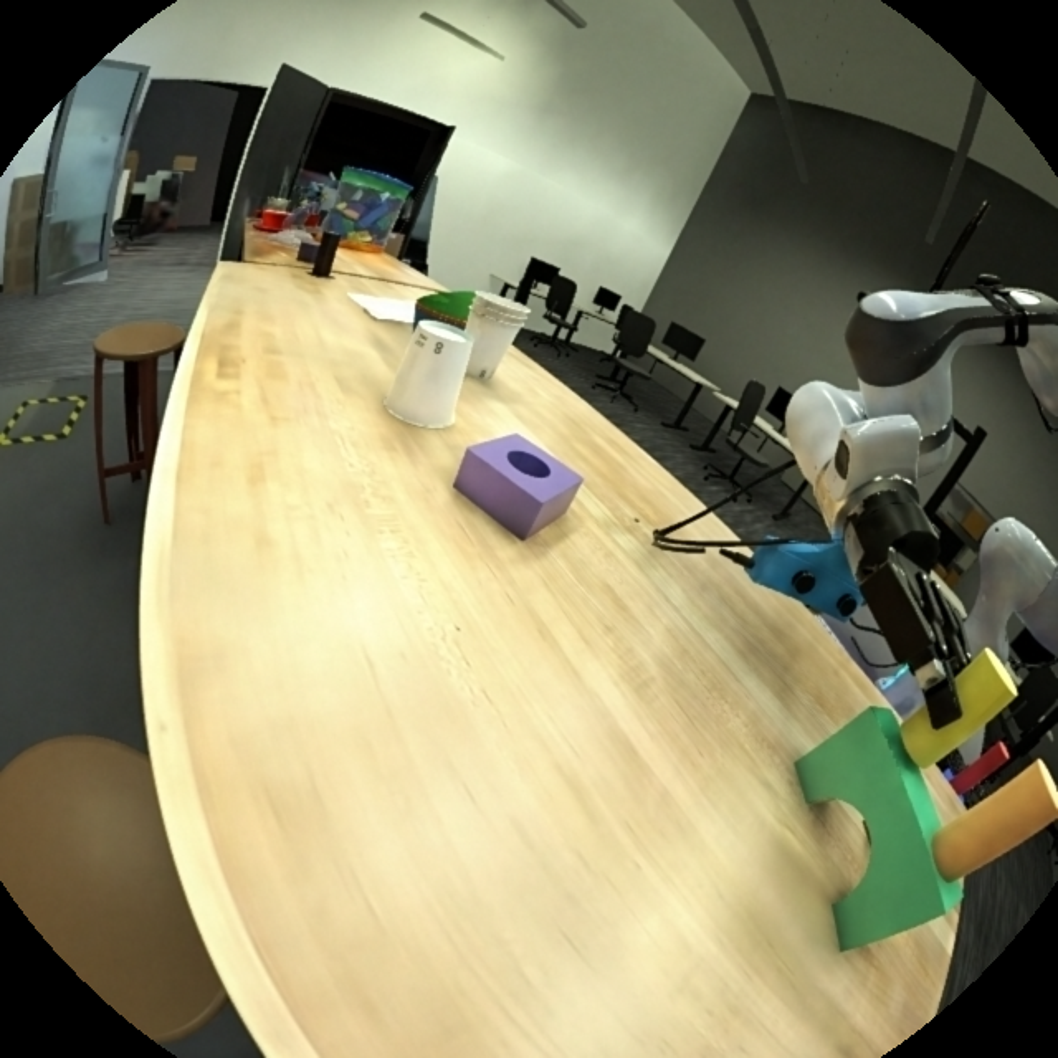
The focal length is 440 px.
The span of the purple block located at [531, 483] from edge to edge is 9.6cm.
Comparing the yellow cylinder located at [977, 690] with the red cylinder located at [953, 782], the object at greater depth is the red cylinder.
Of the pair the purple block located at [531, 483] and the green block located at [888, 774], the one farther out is the purple block.
